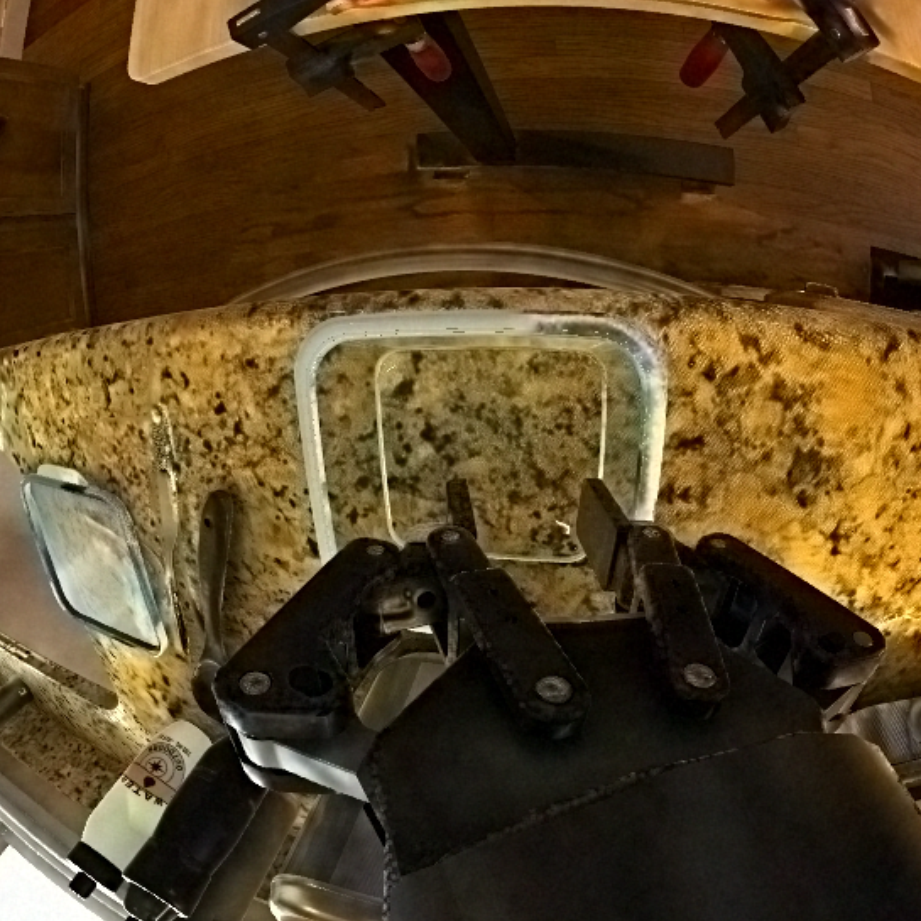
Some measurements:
sideways offset of the serving spoon at x=215, y=528 from fingertips (inches; positive means right):
-7
sideways offset of the clear lid at x=78, y=543 from fingertips (inches; use signs: + is right):
-15
axial distance tip to the serving spoon at x=215, y=528 (inches):
5
the pale curved band at x=377, y=267 side relative to gripper (left/right):
left
